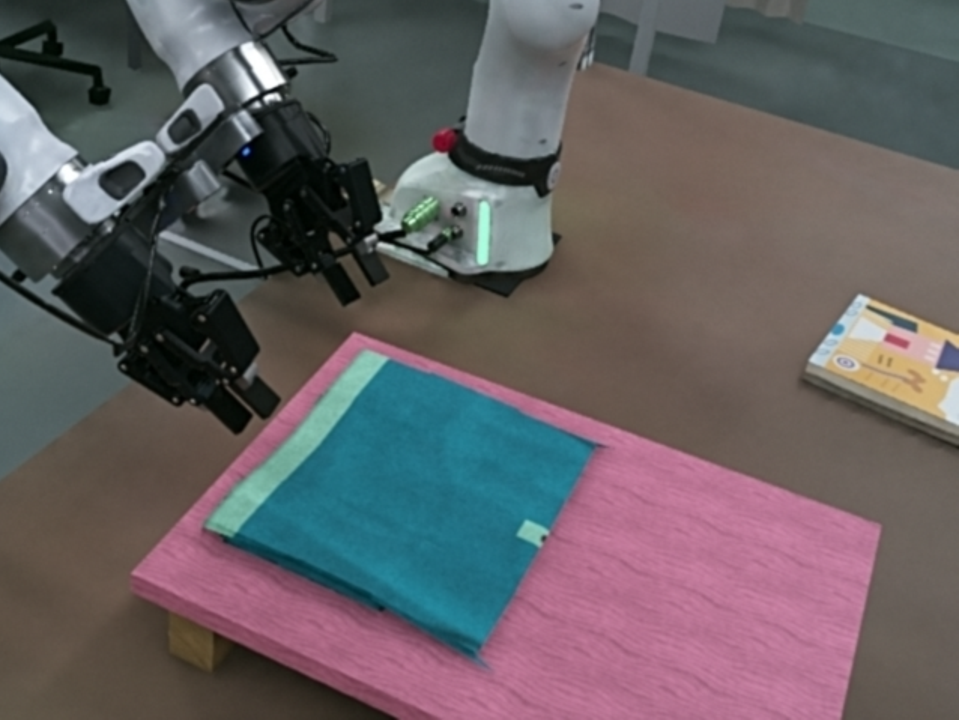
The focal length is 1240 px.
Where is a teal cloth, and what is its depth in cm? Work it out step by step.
Pixel: (426, 474)
Opposite edges: (291, 434), (537, 552)
Span in pixels = √((537 − 291)² + (552 − 434)²) = 273 px
Real span ≈ 22.9 cm
Depth = focal length × real span / span in pixels = 1240 × 22.9 / 273 = 104.0 cm
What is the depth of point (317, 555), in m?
0.916
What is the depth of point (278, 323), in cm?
134.8
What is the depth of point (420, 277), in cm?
145.1
